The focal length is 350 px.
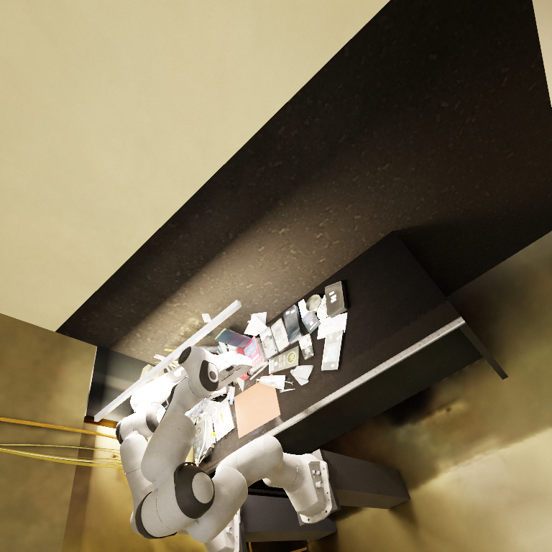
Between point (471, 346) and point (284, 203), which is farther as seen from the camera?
point (471, 346)

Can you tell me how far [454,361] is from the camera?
71.41 inches

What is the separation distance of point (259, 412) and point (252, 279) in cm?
63.2

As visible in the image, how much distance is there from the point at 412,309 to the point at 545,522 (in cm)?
103.1

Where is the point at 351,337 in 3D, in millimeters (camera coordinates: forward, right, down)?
(1529, 327, 267)

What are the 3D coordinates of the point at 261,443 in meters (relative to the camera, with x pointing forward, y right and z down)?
(1.092, -0.044, 0.519)

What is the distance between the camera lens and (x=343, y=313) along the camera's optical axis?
63.39 inches

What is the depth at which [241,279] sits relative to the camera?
1.65 meters

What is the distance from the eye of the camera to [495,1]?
1.09 meters

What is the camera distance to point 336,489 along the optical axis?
132.1cm

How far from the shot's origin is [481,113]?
52.69 inches

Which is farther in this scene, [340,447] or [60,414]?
[340,447]

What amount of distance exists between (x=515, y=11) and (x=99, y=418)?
83.31 inches

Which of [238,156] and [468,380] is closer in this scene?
[238,156]

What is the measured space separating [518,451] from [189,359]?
1.53 m

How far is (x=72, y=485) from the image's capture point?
1289 mm

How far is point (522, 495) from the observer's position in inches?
59.53
